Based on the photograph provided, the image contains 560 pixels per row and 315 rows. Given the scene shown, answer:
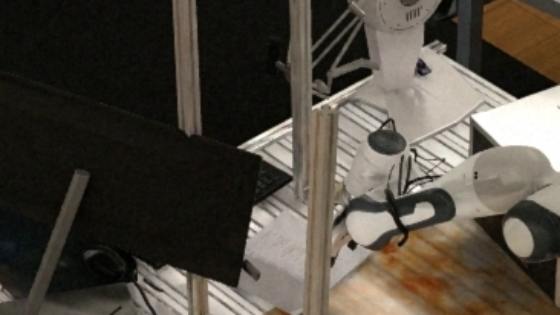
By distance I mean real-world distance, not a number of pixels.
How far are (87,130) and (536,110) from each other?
0.862 metres

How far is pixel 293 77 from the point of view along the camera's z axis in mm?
4712

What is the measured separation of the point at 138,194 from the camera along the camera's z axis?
436.8cm

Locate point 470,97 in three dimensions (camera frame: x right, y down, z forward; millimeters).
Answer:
(387, -123, 5120)

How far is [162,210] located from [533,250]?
694 mm

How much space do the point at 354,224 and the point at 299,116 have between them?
452 mm

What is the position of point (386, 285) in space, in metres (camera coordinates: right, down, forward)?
(0.198, 0.237, 4.672)

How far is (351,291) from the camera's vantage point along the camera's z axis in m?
4.659

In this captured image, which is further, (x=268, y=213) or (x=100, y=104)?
(x=268, y=213)

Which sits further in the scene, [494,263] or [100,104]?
[494,263]

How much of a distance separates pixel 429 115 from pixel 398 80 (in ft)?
0.360

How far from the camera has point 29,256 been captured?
4.747 m

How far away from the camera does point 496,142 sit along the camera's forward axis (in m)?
4.573

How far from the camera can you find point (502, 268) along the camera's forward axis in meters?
4.708

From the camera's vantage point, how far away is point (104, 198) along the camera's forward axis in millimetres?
4392

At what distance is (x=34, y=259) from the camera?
4.740m

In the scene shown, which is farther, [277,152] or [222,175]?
[277,152]
